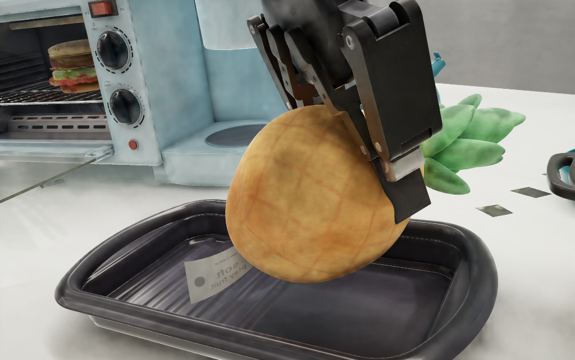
Prompt: Roughly how much farther back than the pineapple plushie at (310, 207) is the point at (3, 244) (cm)? A rough figure will do.
Response: 23 cm.

Prompt: depth of the point at (168, 52)
(Unit: cm) A rough figure will do.
Response: 55 cm.

Prompt: the depth at the point at (379, 176) (cm)? A rough figure will do.
Response: 25 cm.

Prompt: In this picture, how far from the camera is the point at (236, 331) (cm)? A rough figure will do.
Response: 25 cm.

Prompt: What's the z-distance of the point at (307, 326) from the camera (cm)? A rough figure will do.
Response: 30 cm.

Prompt: Which of the two, the point at (489, 76) or the point at (104, 358), is further from the camera?
Response: The point at (489, 76).

